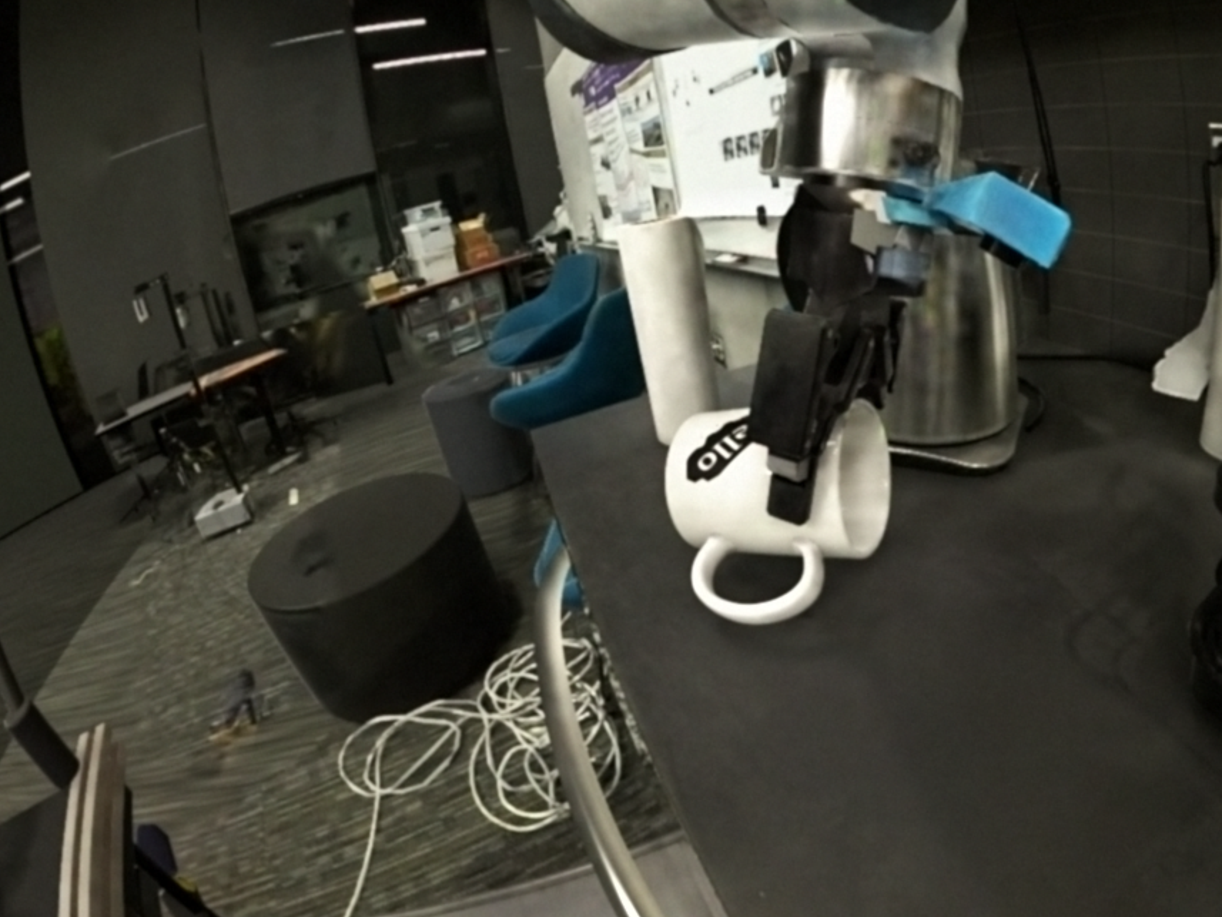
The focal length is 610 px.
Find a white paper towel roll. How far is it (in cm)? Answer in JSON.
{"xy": [679, 387], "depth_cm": 54.0}
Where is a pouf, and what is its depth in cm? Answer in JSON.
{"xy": [415, 623], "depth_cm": 133.4}
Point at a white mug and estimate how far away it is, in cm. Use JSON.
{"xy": [702, 477], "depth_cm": 32.9}
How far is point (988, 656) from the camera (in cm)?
27.0
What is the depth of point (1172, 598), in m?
0.263
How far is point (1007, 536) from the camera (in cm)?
35.3
